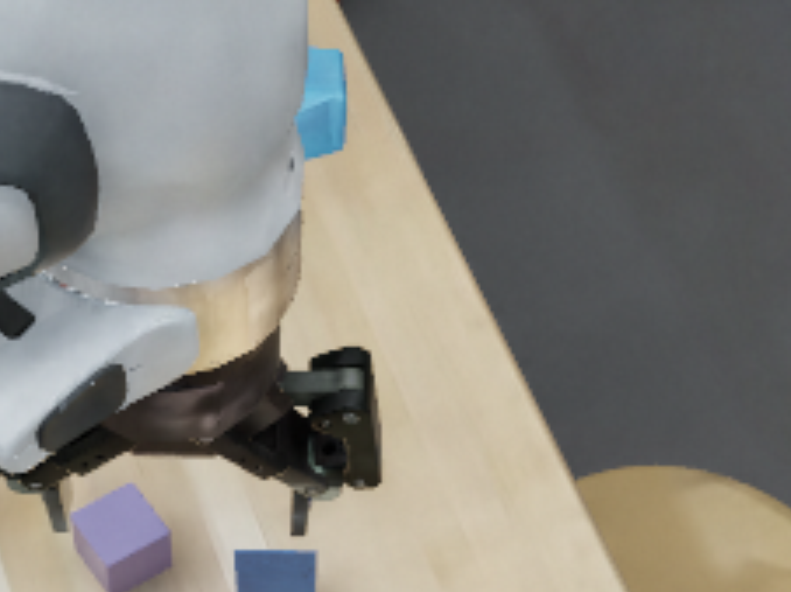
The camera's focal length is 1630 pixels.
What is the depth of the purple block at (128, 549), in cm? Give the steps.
True size ≈ 5.1 cm
Edge pixels: (98, 499), (147, 581)
Size in pixels = √((147 - 98)² + (581 - 499)²) = 96 px
Depth = focal length · true size / size in pixels = 1630 · 5.1 / 96 = 86.6 cm
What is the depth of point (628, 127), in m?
2.460
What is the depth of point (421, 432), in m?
0.939
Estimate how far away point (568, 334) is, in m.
2.256
